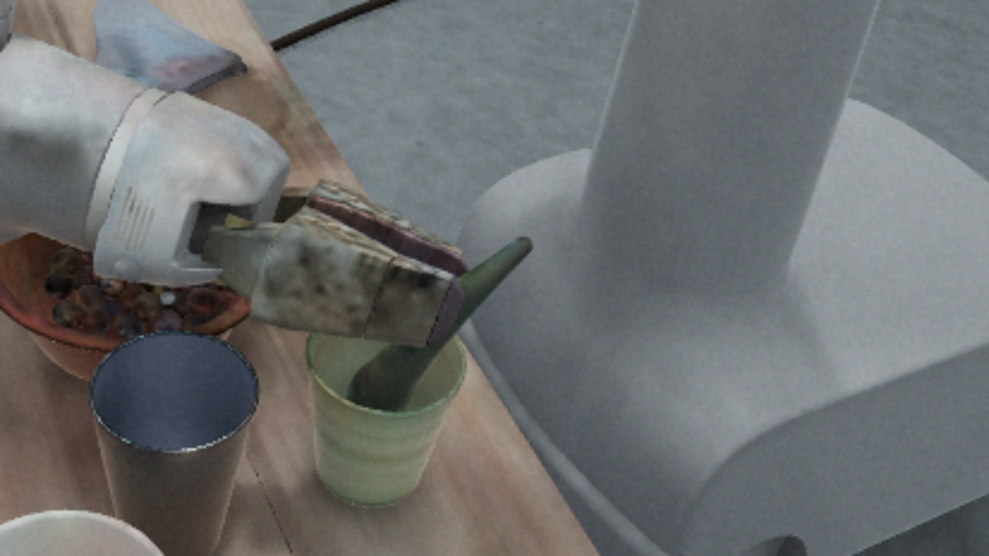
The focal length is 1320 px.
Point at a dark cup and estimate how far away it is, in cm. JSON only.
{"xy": [164, 468], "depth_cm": 57.3}
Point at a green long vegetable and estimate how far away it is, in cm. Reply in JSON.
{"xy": [389, 384], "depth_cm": 62.9}
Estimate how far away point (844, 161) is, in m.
1.269
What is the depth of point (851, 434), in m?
1.058
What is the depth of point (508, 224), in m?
1.170
